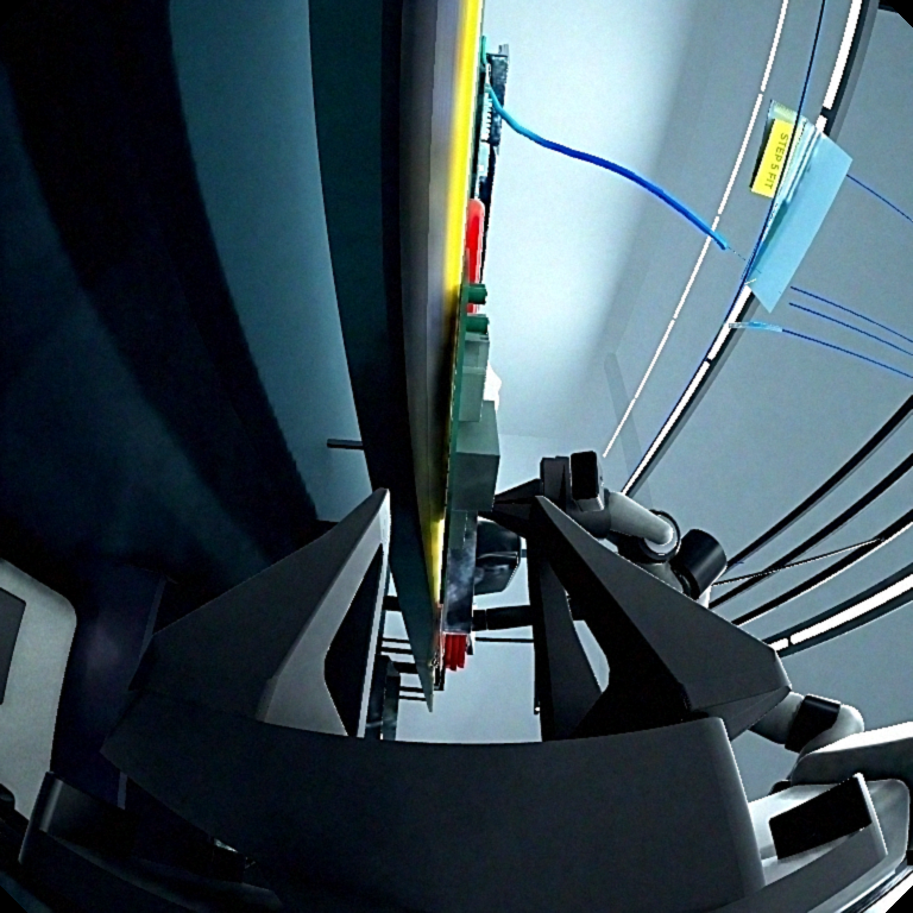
1. Forward distance along the approach axis, fingertips to the grey-green rectangular block seen at (472, 486)? Answer in m. Digits only.
0.012
2. What forward advance puts the fingertips level with point (434, 266)? Answer in m. Digits only.
0.012
3. Whether point (707, 580) is to the gripper's right.
yep
4. Is the gripper going to be short of point (707, 580) even after moving 0.3 metres in the direction it points?
nope
5. Along the viewing direction, how far away is point (422, 272)? Answer in m. Digits only.
0.093
